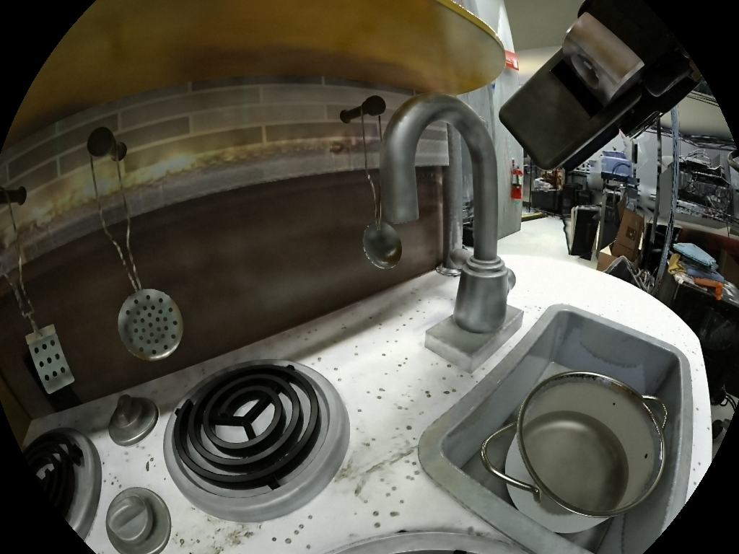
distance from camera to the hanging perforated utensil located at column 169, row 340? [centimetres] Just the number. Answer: 13.9
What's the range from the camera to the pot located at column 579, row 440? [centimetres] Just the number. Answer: 15.8
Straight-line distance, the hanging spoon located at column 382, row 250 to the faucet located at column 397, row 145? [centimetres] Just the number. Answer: 12.0
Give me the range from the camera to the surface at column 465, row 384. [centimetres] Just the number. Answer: 17.7
